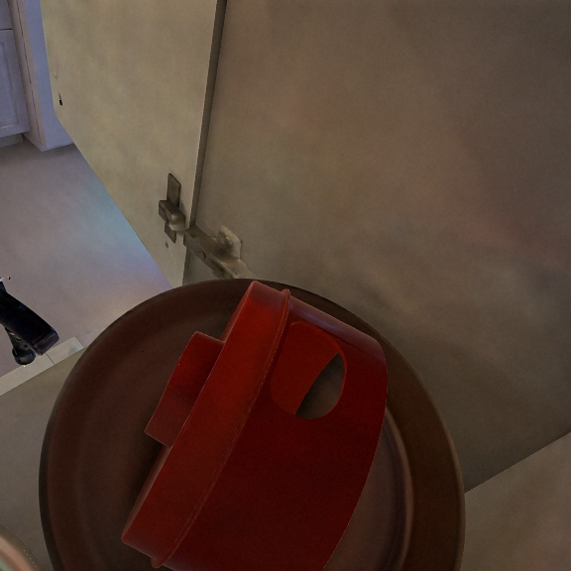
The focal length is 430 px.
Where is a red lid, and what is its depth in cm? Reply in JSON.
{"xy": [246, 465], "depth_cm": 13.3}
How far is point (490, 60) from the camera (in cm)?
17.6
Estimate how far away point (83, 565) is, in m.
0.16
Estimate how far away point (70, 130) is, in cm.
57.3
